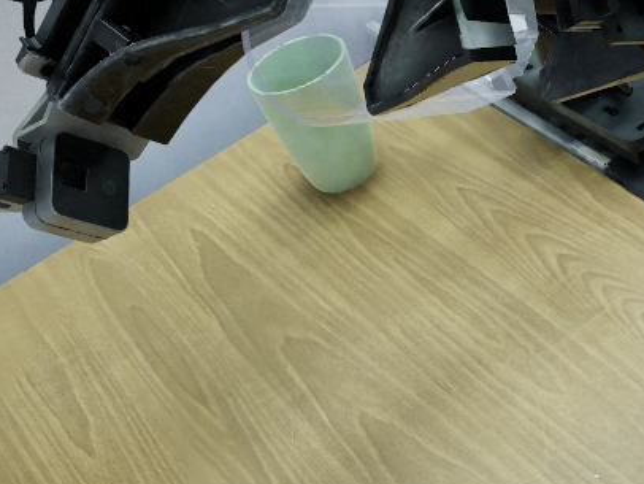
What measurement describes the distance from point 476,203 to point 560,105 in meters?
0.095

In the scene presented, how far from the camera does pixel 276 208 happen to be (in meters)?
1.104

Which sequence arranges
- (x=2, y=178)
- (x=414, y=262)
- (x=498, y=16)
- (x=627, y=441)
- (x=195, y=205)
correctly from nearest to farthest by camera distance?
1. (x=498, y=16)
2. (x=2, y=178)
3. (x=627, y=441)
4. (x=414, y=262)
5. (x=195, y=205)

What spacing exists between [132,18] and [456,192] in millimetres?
475

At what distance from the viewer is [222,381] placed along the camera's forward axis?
96.1 centimetres

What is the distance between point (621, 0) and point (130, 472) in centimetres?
57.1

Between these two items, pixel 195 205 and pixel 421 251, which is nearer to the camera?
pixel 421 251

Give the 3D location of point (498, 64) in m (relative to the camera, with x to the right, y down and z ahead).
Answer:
(0.056, -0.056, 0.443)

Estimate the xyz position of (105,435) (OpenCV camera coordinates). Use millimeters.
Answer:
(-146, 131, 964)

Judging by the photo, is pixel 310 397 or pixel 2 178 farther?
pixel 310 397

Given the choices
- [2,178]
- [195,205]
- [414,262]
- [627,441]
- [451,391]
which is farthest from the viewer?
[195,205]

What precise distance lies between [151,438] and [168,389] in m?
0.045

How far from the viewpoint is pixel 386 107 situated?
0.493 metres

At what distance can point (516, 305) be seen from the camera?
0.907 m

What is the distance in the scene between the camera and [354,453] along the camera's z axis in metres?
0.859

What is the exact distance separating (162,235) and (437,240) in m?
0.253

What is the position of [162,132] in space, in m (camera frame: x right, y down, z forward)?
(-0.070, -0.048, 0.622)

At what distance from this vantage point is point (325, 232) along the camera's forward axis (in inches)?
41.45

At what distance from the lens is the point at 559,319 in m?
0.881

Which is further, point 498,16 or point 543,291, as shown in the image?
point 543,291

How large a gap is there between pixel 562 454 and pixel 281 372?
22.5cm

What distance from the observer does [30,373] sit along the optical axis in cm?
105.5

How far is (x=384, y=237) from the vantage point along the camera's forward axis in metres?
1.020
